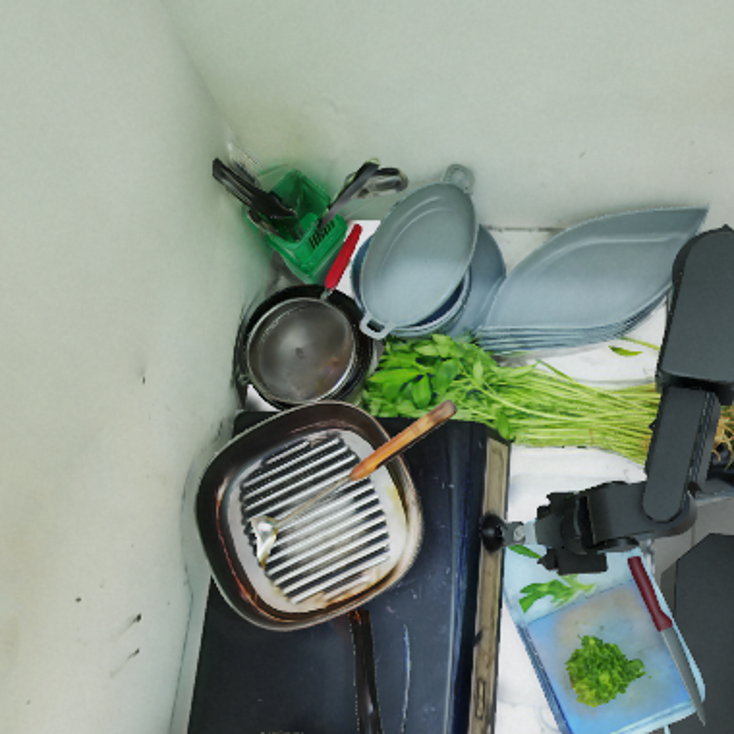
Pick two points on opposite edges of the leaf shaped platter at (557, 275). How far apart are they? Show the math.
True size ≈ 15.3 cm
Edges: (583, 222), (600, 326)
Size in pixels = √((600 − 583)² + (326 − 222)²) = 105 px
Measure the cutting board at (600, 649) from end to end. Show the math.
True size ≈ 17.1 cm
Edges: (579, 599), (634, 727)
Size in pixels = √((634 − 579)² + (727 − 599)²) = 139 px
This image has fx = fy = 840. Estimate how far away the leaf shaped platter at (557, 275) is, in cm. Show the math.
Depth = focal length × true size ÷ size in pixels = 840 × 15.3 ÷ 105 = 122.4 cm
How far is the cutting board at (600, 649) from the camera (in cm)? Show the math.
Depth = focal length × true size ÷ size in pixels = 840 × 17.1 ÷ 139 = 103.3 cm
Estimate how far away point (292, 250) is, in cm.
115.6
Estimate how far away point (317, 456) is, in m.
1.087
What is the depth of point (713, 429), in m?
0.937
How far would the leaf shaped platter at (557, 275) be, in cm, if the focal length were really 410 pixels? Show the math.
Depth = focal length × true size ÷ size in pixels = 410 × 15.3 ÷ 105 = 59.7 cm
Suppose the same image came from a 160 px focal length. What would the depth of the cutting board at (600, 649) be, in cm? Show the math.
Depth = focal length × true size ÷ size in pixels = 160 × 17.1 ÷ 139 = 19.7 cm
